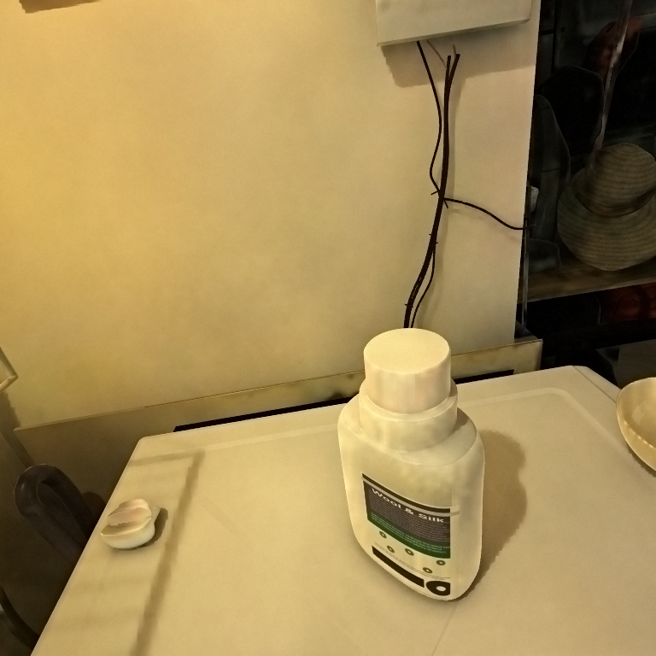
How far does the camera sit from the small white detergent bottle at (398, 494)? 290 mm
Say how far the point at (399, 625) is from the small white detergent bottle at (398, 494). 127 mm
How far does the camera sit from the point at (226, 212)? 561 mm
how far apart the point at (1, 73) and the point at (612, 571) 834 mm
nearer the camera? the point at (140, 44) or the point at (612, 571) the point at (612, 571)
Which is closer to the camera if you compare the point at (312, 570) and the point at (1, 73)? the point at (312, 570)
Tell me if the point at (399, 625) is farther away than the point at (620, 154). True or false? false
